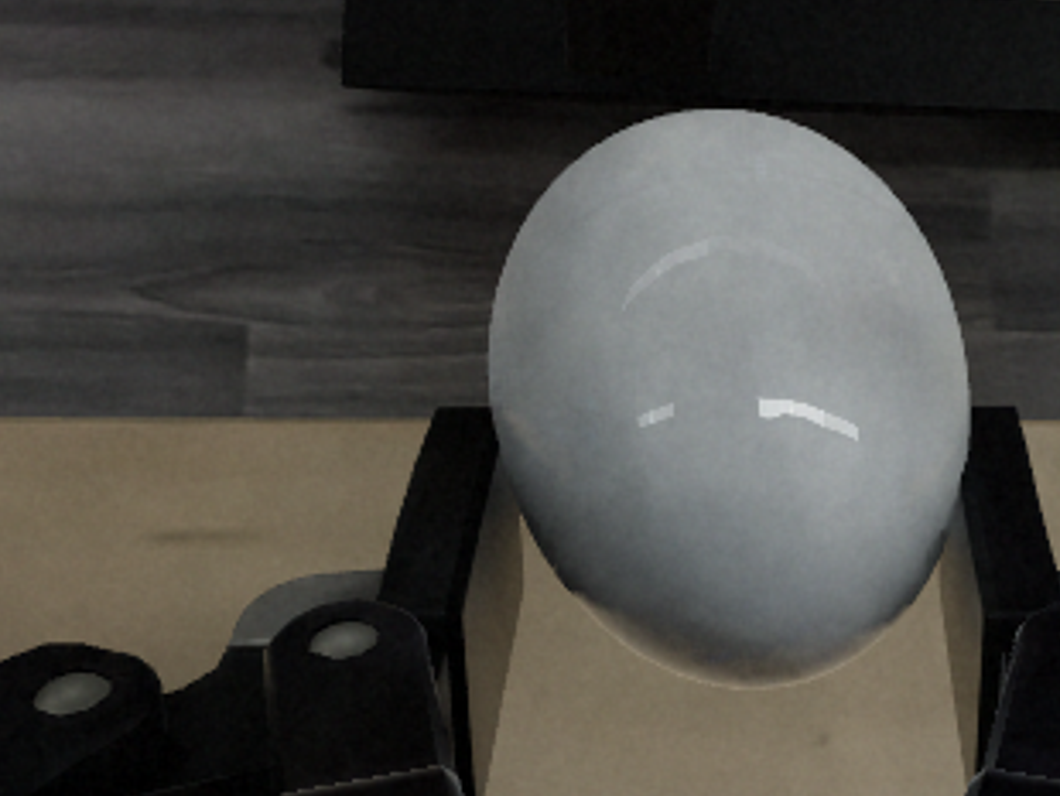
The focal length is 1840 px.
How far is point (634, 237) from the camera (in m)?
0.160
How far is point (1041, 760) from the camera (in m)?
0.123
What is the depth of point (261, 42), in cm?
125.6
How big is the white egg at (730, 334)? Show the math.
Physical size ≈ 5.3 cm
Opposite edges: (730, 109), (730, 686)
Size in the image = 686 − 109 = 577 px
